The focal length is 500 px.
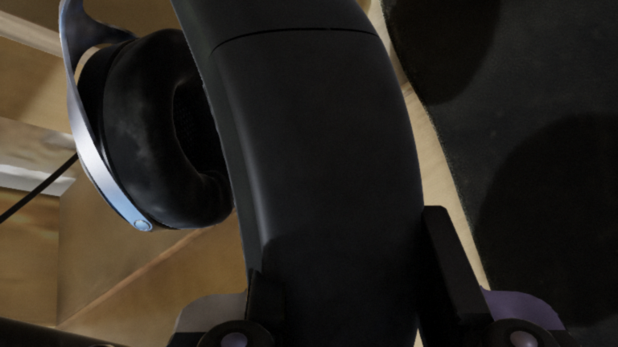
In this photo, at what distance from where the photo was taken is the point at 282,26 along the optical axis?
3.80 inches

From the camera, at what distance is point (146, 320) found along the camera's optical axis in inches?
24.87

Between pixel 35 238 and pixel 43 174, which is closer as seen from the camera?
pixel 35 238

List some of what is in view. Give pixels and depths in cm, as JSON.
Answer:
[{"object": "black cable", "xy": [46, 182], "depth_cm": 39.0}]

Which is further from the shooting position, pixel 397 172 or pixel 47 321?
pixel 47 321

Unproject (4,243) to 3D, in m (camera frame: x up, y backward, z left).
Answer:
(-0.111, -0.788, 0.482)

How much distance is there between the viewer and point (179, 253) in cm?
61.1

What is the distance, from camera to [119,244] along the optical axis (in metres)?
0.693

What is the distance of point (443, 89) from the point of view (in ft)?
1.235

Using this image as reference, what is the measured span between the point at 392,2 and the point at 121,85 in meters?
0.278

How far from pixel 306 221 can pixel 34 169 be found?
0.931m

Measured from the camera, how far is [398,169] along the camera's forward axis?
0.104 m

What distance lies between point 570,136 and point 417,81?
0.390ft

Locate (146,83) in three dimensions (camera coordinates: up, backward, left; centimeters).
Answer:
(3.9, -21.7, 7.1)

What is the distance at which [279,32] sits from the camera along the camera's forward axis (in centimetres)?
9.5

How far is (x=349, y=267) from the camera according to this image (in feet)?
0.316

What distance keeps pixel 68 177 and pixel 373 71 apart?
0.947 meters

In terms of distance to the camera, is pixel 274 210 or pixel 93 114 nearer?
pixel 274 210
